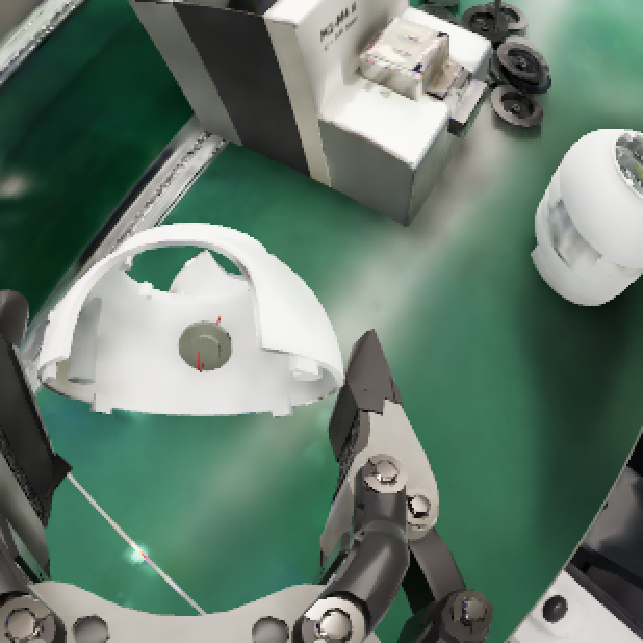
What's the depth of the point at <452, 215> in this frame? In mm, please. ~293mm
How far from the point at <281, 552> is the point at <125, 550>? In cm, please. ~10.0cm
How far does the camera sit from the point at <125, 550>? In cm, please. ~24.6cm
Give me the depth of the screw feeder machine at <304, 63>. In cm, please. ~19.8cm
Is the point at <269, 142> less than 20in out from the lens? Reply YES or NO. YES
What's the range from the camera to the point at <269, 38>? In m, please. ~0.192m
